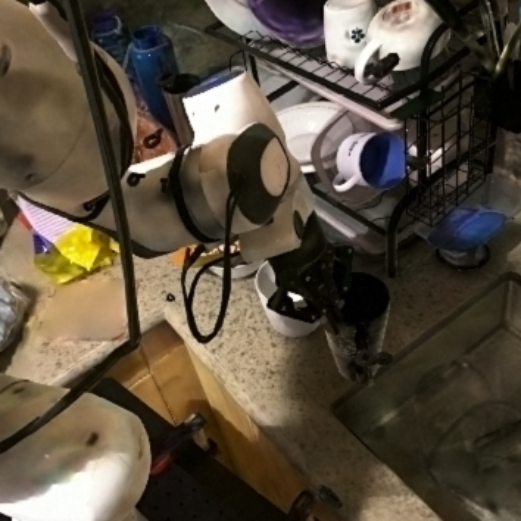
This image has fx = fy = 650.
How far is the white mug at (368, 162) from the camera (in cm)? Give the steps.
True size: about 9.1 cm
Endpoints: (367, 132), (369, 186)
Size in the image = sqrt((369 - 367)^2 + (186 - 132)^2) = 54 px
Depth = focal length * true size / size in the image = 650 * 9.1 / 54 = 109.5 cm
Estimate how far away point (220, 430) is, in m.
1.501
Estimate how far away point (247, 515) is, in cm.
87.3
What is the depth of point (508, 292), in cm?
109.4
